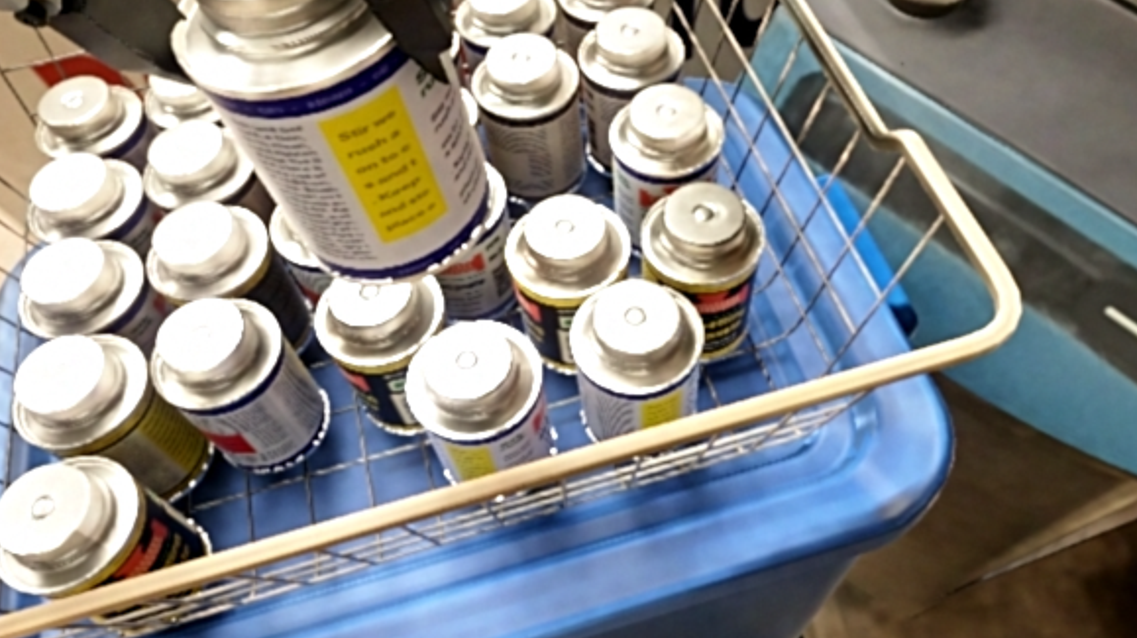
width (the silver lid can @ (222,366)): 6 centimetres
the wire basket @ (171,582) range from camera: 30 centimetres
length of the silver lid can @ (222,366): 11 centimetres
